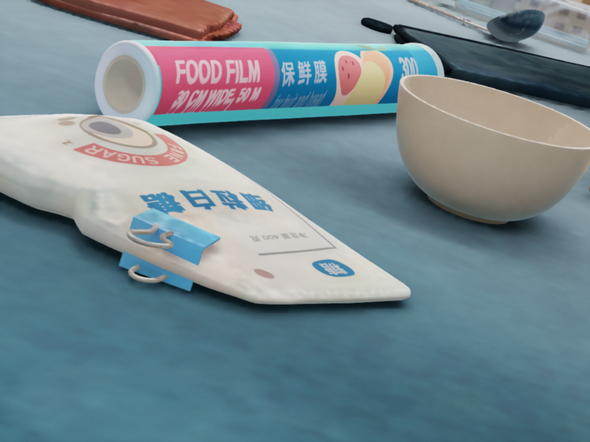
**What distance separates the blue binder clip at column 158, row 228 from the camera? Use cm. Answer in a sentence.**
The estimated depth of the blue binder clip at column 158, row 228 from the camera is 55.1 centimetres.

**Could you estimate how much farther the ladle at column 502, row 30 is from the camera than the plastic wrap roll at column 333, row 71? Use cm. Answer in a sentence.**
The offset in depth of the ladle at column 502, row 30 relative to the plastic wrap roll at column 333, row 71 is 54.0 centimetres.

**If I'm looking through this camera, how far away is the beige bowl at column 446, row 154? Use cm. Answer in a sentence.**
The beige bowl at column 446, row 154 appears at a camera distance of 72.5 centimetres.

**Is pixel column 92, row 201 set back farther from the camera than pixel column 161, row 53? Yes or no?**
no

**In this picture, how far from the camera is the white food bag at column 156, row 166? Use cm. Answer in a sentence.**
The depth at the white food bag at column 156, row 166 is 59.9 centimetres.

